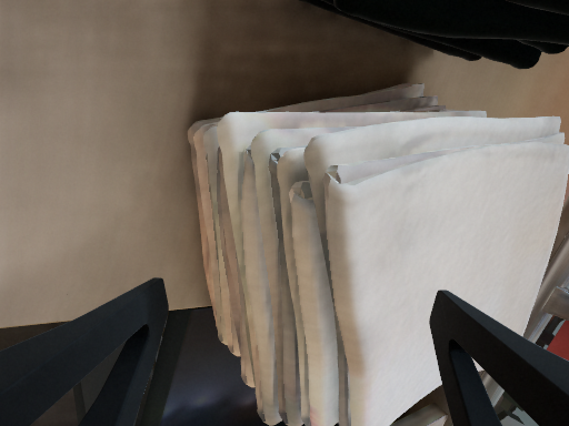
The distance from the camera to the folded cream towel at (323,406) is 14.2 cm.
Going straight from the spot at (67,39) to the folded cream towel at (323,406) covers 18.4 cm.
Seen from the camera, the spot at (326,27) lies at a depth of 21.2 cm.
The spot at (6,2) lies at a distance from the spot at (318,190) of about 13.9 cm.
